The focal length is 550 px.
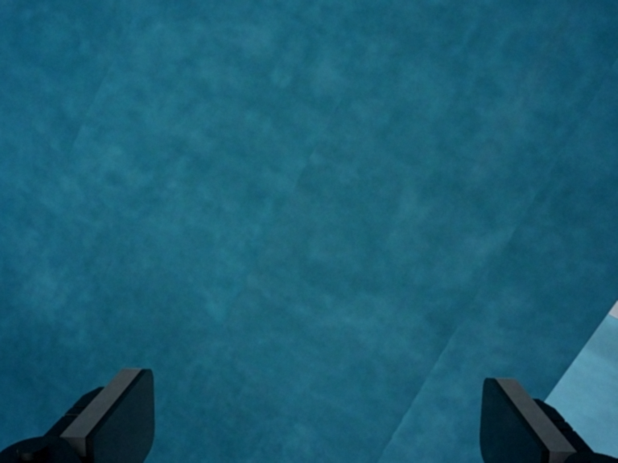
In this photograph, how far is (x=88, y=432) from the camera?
4.22 inches

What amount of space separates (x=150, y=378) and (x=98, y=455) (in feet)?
0.107

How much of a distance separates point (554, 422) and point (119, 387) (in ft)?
0.325

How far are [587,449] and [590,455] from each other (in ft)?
0.042

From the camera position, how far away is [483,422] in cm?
14.0

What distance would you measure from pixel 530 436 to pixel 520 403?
0.015 m

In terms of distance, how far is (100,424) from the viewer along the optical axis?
0.361 ft

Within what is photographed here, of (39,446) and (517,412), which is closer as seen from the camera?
(39,446)

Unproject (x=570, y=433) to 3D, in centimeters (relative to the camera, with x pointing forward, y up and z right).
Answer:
(11.8, -4.3, 5.6)

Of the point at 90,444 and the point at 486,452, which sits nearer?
the point at 90,444

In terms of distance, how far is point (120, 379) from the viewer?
131 millimetres

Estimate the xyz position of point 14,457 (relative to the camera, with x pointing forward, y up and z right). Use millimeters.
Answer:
(96, -40, -52)

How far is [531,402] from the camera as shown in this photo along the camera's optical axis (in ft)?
0.404

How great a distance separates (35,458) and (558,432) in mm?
99

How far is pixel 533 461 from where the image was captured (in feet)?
0.349

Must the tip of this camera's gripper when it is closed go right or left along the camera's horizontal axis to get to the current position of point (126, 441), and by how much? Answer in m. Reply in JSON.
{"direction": "left", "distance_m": 0.043}

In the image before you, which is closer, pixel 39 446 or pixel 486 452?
pixel 39 446

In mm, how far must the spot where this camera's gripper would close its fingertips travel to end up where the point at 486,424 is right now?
44

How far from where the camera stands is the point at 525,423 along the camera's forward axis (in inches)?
4.47

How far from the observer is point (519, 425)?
0.376 feet

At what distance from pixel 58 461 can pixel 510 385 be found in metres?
0.099

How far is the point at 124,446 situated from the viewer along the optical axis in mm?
122

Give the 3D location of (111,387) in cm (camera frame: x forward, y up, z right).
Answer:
(12.7, -3.6, -4.6)

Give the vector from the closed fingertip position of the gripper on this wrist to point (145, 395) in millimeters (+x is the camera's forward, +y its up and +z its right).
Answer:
(-12, 4, -43)
